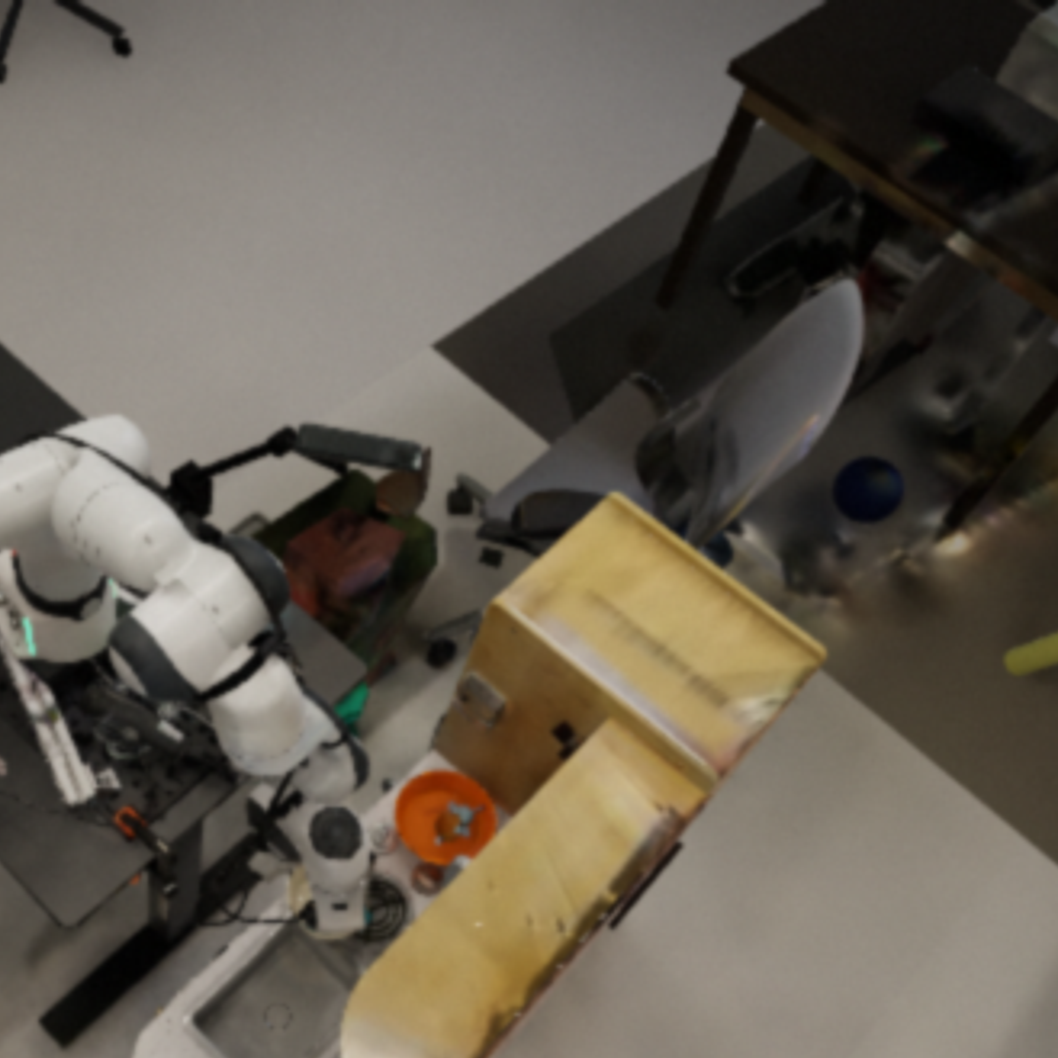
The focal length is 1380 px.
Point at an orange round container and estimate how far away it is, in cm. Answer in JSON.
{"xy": [413, 831], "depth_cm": 216.6}
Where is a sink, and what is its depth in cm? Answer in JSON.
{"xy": [242, 1011], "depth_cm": 207.4}
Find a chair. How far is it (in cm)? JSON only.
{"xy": [532, 509], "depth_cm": 226.1}
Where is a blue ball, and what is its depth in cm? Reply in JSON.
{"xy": [863, 496], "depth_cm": 326.5}
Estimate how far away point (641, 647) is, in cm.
189.3
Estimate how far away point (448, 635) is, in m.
2.966
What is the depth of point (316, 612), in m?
2.655
